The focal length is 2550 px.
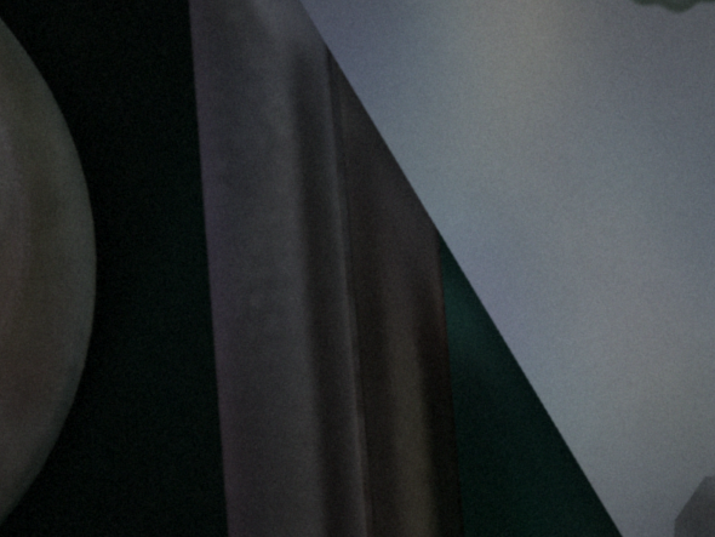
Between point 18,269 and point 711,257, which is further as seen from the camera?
point 711,257

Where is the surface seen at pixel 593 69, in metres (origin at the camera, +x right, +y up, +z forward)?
(0.046, 0.039, 0.497)

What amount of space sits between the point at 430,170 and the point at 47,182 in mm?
84

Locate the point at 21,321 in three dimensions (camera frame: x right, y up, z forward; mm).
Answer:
(-57, -9, 430)

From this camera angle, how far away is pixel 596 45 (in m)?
0.497

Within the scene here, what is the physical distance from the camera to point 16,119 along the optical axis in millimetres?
430

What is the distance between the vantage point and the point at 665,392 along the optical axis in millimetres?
489

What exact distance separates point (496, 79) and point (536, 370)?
57 mm

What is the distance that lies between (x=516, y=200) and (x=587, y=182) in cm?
1.4

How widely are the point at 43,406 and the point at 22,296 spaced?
43 millimetres

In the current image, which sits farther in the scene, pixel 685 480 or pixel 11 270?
pixel 685 480

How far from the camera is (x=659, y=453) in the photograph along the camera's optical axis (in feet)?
1.598

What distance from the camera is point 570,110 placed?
0.496 meters

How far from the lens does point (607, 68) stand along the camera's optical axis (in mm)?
497

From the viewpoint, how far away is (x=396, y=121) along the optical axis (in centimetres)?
49.6

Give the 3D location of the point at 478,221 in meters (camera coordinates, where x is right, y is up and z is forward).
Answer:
(0.023, 0.009, 0.493)

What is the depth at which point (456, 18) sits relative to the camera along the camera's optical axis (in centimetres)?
49.9

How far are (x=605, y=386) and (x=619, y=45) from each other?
0.219 feet

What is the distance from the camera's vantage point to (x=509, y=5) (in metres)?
0.499

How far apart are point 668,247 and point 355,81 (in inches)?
2.71

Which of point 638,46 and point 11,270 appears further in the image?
point 638,46
